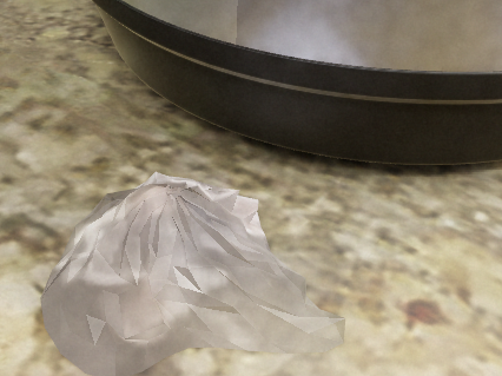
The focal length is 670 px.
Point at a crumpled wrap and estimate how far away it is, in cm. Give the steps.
Location: (137, 257)
Opposite edges: (174, 176), (197, 347)
Apparent size = √((197 − 174)² + (347 − 176)²) = 173 px
Actual size ≈ 4.5 cm
Distance from the camera = focal length × actual size / apparent size = 670 × 4.5 / 173 = 17.4 cm
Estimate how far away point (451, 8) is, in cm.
16.0
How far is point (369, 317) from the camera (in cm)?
17.0
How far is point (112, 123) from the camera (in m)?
0.24
